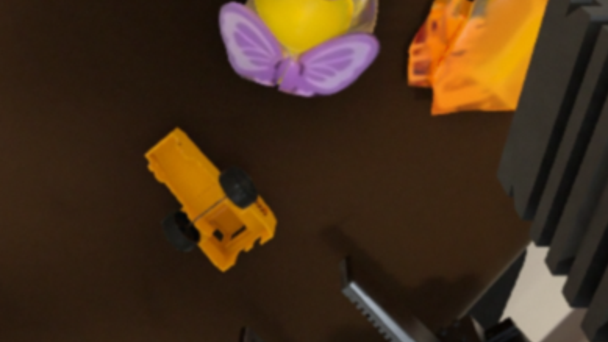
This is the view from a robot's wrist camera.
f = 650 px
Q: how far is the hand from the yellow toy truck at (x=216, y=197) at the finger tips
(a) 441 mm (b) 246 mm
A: b
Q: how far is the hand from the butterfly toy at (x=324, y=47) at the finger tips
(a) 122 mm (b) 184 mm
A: b
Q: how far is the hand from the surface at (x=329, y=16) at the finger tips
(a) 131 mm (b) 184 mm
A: b
